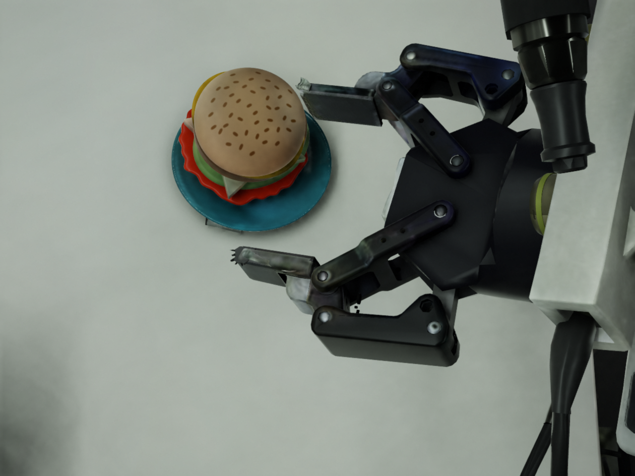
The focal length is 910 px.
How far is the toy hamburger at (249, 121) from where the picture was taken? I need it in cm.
51.3 centimetres
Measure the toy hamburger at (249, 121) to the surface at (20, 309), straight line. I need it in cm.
17.3 centimetres
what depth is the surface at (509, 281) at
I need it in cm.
36.9 centimetres
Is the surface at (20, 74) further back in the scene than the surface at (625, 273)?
yep
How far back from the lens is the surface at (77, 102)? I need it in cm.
58.5 centimetres
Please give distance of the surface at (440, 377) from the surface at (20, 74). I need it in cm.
33.0 centimetres
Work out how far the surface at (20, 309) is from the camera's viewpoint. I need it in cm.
52.9 centimetres
